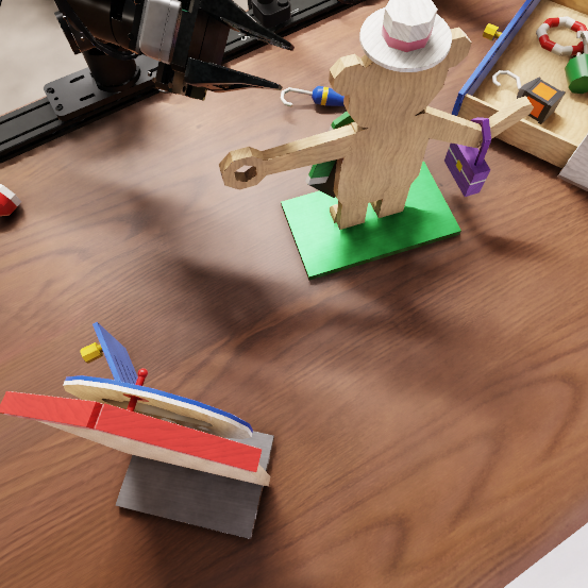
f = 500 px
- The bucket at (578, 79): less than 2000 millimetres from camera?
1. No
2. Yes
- 2. Yes
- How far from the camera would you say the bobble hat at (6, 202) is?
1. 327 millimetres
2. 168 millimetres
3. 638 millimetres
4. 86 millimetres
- 3. 638 millimetres
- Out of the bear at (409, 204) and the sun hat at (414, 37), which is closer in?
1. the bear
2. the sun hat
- 2. the sun hat
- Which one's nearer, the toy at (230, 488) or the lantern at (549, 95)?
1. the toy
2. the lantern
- 1. the toy
